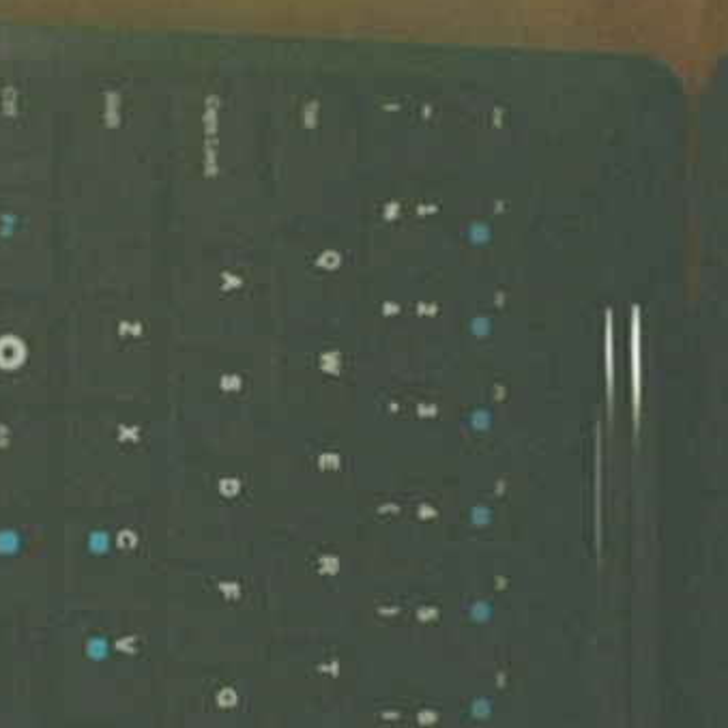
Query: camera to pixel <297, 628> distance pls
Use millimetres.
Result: 261 mm
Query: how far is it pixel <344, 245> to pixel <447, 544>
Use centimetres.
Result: 5.4 cm
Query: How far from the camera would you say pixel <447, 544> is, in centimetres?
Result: 26.4 cm
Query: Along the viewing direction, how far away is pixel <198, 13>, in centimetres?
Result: 29.6 cm
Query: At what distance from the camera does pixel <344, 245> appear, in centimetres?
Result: 26.9 cm
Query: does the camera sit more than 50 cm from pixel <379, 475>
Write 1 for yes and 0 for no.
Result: 0
